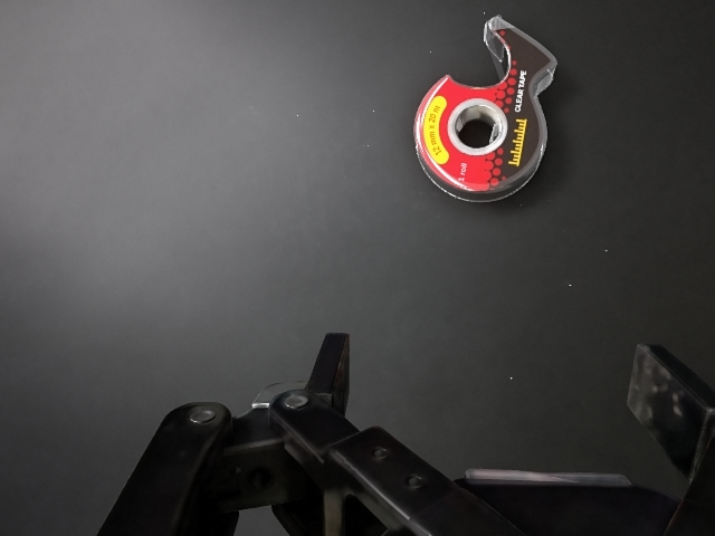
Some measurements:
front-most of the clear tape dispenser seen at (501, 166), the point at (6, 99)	the clear tape dispenser seen at (501, 166)
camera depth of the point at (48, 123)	32.1 cm
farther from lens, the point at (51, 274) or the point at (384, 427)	the point at (51, 274)
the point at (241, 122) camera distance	30.0 cm
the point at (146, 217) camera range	30.3 cm
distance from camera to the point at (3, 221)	31.8 cm
